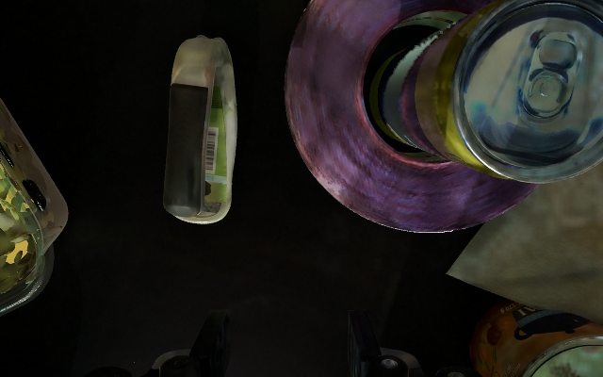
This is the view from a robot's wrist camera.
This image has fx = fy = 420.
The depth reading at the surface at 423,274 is 285mm.
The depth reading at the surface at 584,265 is 258mm.
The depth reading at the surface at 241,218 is 277mm.
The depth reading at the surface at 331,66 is 213mm.
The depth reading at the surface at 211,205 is 247mm.
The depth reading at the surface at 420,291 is 287mm.
